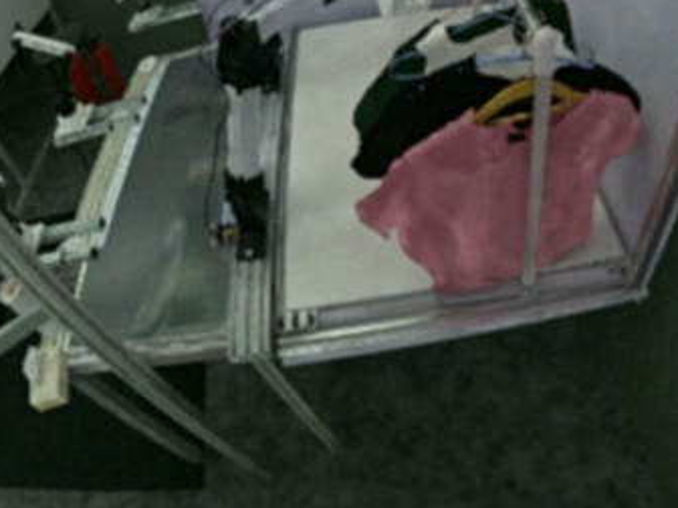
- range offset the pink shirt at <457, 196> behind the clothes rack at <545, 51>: 0.22 m
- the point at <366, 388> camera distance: 1.76 m
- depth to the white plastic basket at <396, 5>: 1.21 m
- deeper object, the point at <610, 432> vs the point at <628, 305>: the point at <610, 432>
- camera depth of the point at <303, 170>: 1.32 m
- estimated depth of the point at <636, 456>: 1.39 m
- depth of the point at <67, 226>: 1.35 m
